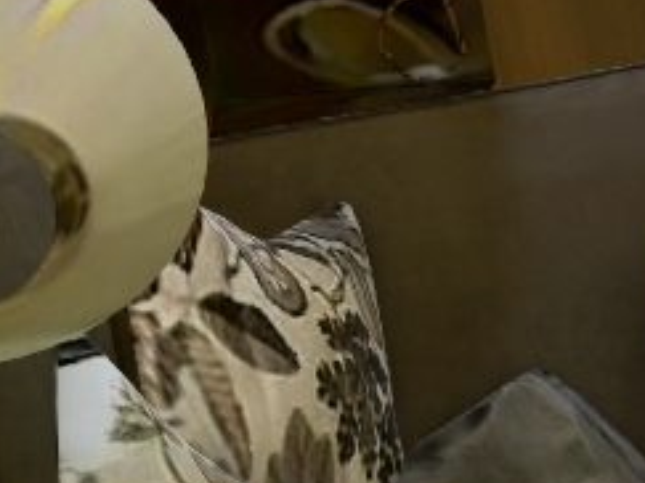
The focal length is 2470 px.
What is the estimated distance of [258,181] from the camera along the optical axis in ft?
7.37

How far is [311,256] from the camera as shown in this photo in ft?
7.03

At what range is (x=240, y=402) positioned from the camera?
76.89 inches

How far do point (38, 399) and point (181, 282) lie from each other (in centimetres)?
15.2

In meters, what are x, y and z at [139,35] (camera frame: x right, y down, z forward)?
(-0.116, -0.131, 1.580)

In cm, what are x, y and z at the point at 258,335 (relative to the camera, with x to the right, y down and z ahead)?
(-5.1, 7.6, 199.7)

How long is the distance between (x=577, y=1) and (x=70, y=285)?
139.8cm

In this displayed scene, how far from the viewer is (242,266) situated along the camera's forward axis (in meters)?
2.00

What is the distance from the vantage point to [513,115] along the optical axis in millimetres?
2289

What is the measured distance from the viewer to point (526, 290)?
88.23 inches

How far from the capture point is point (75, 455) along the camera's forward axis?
5.757 ft

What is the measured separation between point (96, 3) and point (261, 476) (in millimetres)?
521

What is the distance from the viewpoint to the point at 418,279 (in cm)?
223.2

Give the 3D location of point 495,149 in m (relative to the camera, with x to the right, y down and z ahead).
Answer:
(0.159, -0.084, 2.274)

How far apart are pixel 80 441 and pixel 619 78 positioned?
771 millimetres

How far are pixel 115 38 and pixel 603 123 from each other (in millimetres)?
829

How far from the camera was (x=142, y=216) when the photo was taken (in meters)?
1.57
